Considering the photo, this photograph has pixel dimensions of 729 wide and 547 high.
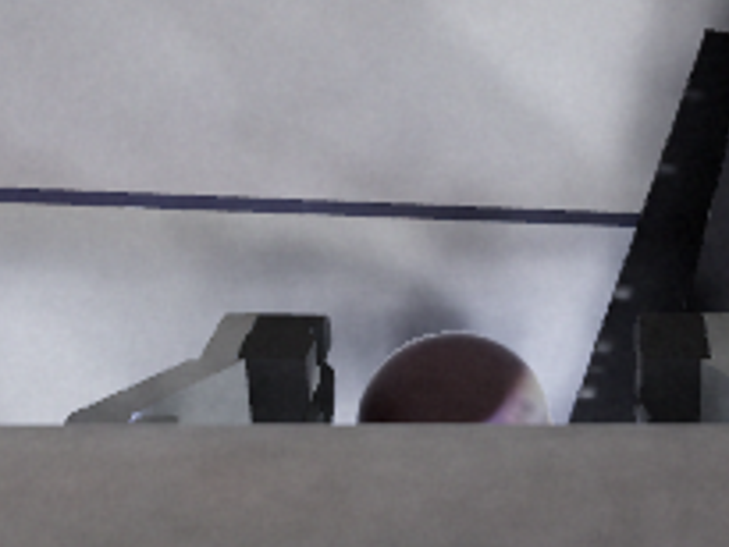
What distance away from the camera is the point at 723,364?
177 mm

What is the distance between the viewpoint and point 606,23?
17.7cm

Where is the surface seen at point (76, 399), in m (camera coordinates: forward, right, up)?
(0.228, -0.044, -0.020)

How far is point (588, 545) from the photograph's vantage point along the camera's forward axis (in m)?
0.128

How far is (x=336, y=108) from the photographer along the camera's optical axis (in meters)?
0.188

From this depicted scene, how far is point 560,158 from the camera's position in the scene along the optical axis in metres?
0.193

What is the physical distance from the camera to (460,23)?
0.178 metres

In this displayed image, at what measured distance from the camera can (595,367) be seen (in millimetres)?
218

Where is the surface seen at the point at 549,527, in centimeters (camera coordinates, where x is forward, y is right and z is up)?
(13.2, 1.8, -2.4)

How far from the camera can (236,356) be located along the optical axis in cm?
18.9

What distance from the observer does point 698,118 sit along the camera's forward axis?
185 millimetres

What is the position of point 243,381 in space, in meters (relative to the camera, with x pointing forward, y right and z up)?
(0.189, -0.016, -0.014)
